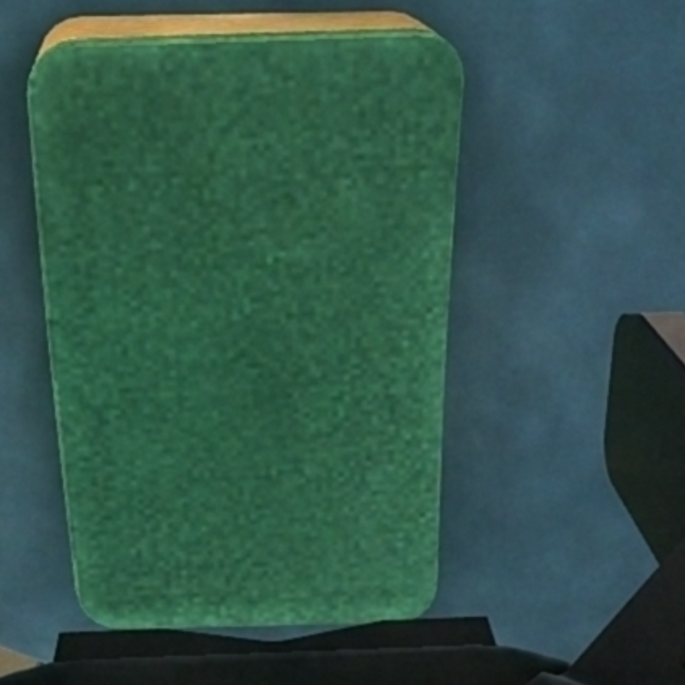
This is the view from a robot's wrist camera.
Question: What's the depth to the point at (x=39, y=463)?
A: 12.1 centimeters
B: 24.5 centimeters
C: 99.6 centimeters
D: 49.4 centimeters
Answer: B: 24.5 centimeters

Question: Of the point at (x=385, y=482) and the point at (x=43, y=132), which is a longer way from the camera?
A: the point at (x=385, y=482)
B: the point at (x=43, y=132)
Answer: A: the point at (x=385, y=482)

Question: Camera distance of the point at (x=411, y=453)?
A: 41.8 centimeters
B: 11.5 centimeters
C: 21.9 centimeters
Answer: C: 21.9 centimeters

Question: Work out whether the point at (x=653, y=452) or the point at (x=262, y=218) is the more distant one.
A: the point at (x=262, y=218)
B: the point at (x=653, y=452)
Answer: A: the point at (x=262, y=218)

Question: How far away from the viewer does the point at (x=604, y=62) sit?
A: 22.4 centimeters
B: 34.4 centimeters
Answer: A: 22.4 centimeters

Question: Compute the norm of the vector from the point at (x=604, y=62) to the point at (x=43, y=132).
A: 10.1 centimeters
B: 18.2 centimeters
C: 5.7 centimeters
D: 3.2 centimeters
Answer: A: 10.1 centimeters

